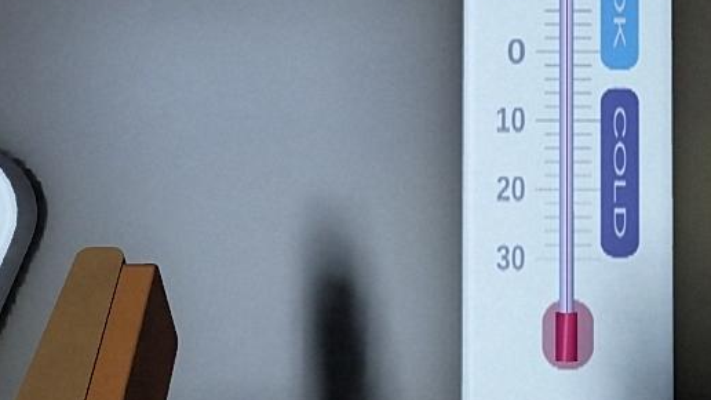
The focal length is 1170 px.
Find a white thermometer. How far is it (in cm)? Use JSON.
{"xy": [553, 42], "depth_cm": 17.1}
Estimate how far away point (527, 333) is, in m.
0.169
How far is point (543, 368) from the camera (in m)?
0.169
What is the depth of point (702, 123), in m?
0.179
